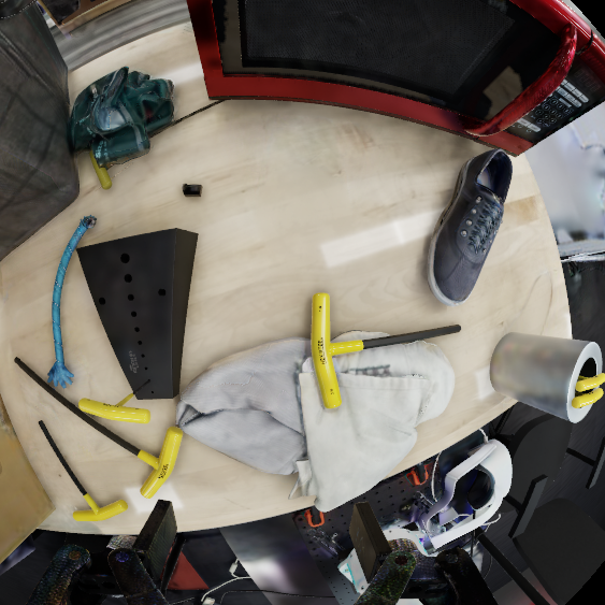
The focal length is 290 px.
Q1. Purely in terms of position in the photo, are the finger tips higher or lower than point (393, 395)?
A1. In the photo, the finger tips appear lower than point (393, 395).

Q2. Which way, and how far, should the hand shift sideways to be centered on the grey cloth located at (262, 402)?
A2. Roughly 0.3 centimetres left.

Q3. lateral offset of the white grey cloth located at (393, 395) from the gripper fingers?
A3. For the white grey cloth located at (393, 395): 14.5 centimetres right.

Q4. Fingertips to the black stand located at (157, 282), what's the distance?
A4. That's about 24.3 centimetres.

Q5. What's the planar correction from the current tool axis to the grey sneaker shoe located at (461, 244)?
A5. The in-plane displacement from the gripper axis to the grey sneaker shoe located at (461, 244) amounts to 23.2 centimetres right and 17.0 centimetres up.

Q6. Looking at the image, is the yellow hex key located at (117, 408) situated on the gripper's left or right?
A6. Confirmed: left.

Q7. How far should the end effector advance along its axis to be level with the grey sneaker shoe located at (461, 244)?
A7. I'd say 16.8 centimetres.

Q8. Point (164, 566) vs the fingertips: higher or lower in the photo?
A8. In the photo, point (164, 566) appears lower than the fingertips.

